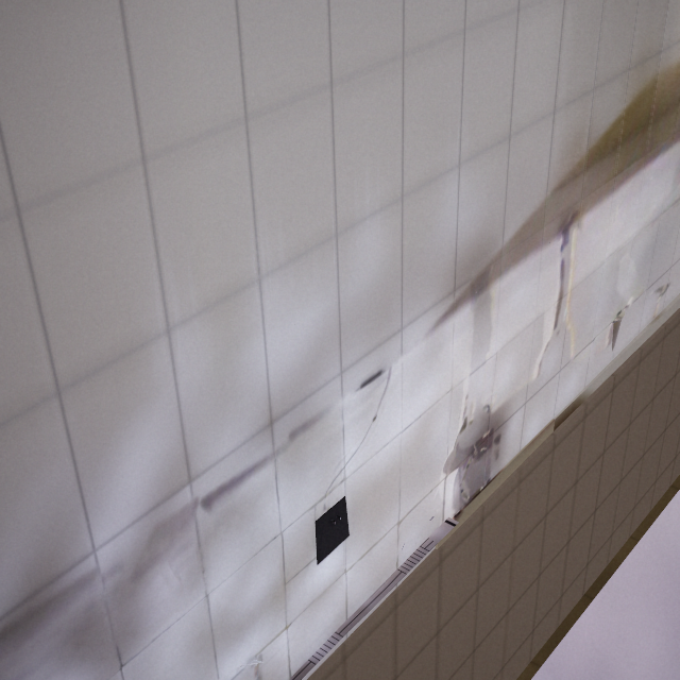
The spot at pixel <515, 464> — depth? 2.05 m.
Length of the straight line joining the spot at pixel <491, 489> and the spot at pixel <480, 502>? 0.04 m.
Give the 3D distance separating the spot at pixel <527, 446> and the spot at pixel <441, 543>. 0.33 m.
